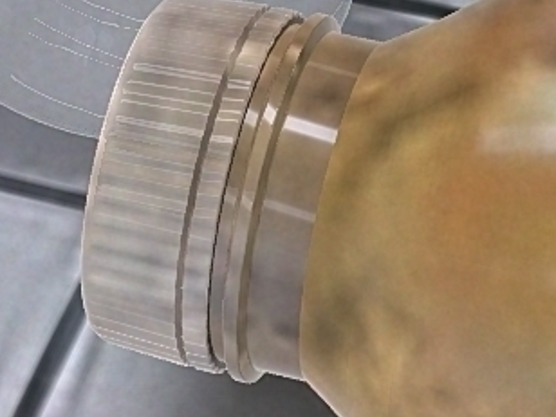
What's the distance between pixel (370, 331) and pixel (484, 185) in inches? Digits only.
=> 0.8
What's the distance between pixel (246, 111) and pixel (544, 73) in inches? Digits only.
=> 1.3
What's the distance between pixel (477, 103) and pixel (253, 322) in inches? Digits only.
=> 1.4
